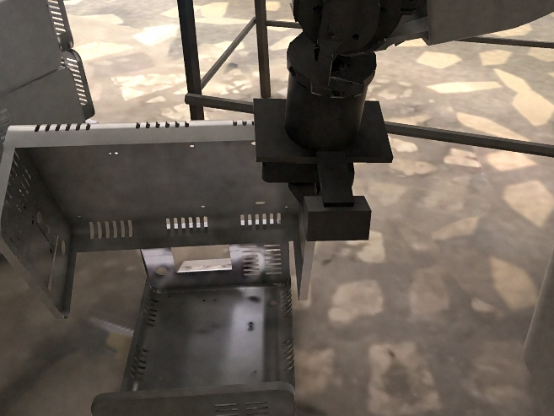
- I'd like the distance from the camera to the grey metal chassis at 136,183. I need it in centimeters. Leave out the unit.
= 62.3
- Estimate the camera's range to point 393,19. I need it in centimeters. Leave out the unit.
= 36.0
- I want to know how far point 121,175 is from point 157,232. I need it in centimeters. Leave out the unit.
= 10.0
- If I'm looking through this camera, how far away is point 86,86 (centimeters)? Leave out the unit.
= 94.7
- Say the depth of point 344,202. I need it in centimeters. Leave out the unit.
= 39.5
